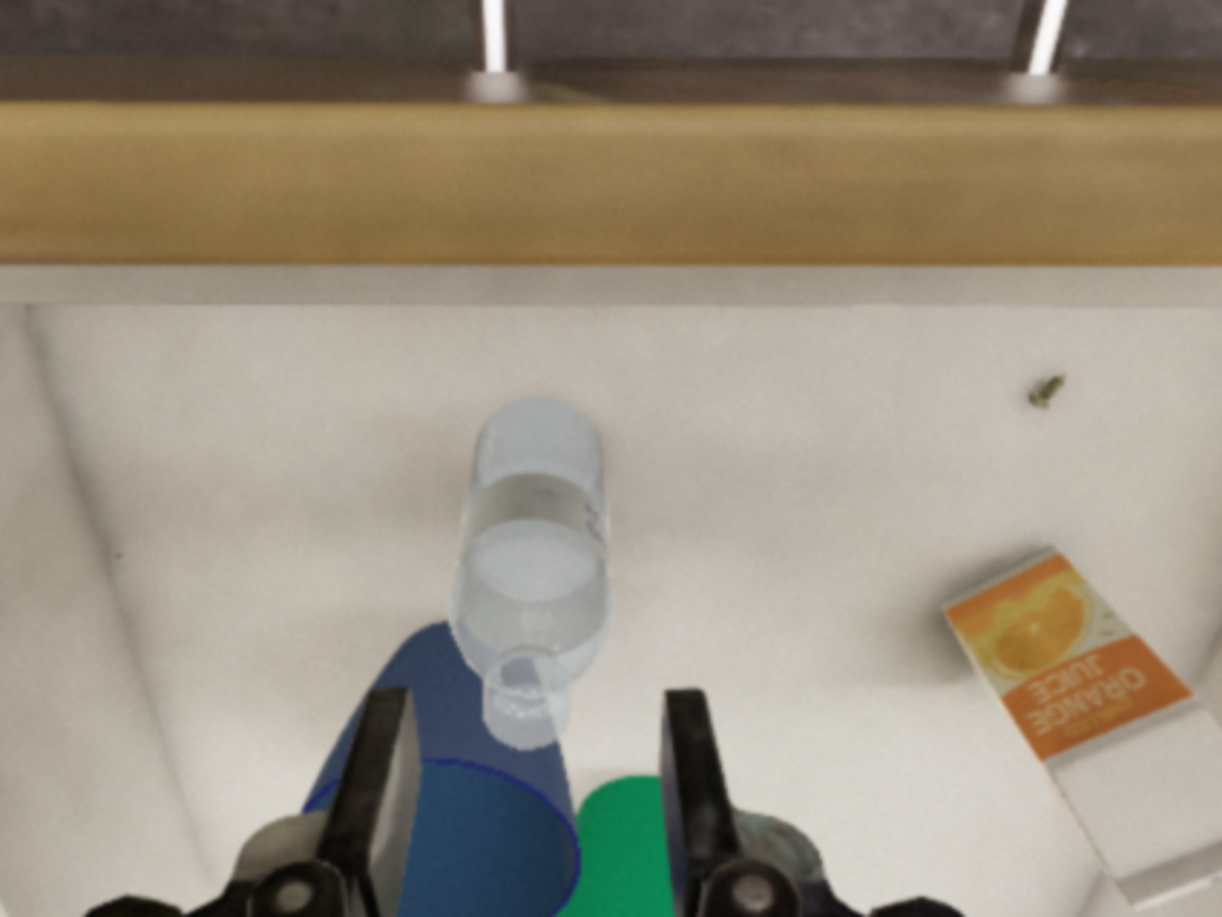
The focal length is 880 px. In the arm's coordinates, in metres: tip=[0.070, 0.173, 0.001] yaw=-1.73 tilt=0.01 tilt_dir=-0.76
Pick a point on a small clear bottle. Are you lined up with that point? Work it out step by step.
Small clear bottle: pixel (544, 449)
Spot straight below the gripper: (536, 700)
Offset right in the picture: about 0.001 m
Offset up in the picture: about 0.014 m
Picture right, in the arm's axes = (cos(yaw), sin(yaw)) = (cos(-1.73), sin(-1.73)) = (-0.159, -0.987)
Picture up, in the arm's axes = (-sin(yaw), cos(yaw)) = (0.987, -0.159)
Move = offset right * picture right + offset up * picture up = 0.001 * (-0.159, -0.987) + 0.014 * (0.987, -0.159) = (0.014, -0.003) m
Target = tip + move = (0.070, 0.173) + (0.014, -0.003) = (0.084, 0.170) m
Distance to move = sqrt(0.014^2 + (-0.003)^2) = 0.014 m
Lined up (within 0.02 m)? 0.014 < 0.02, so yes
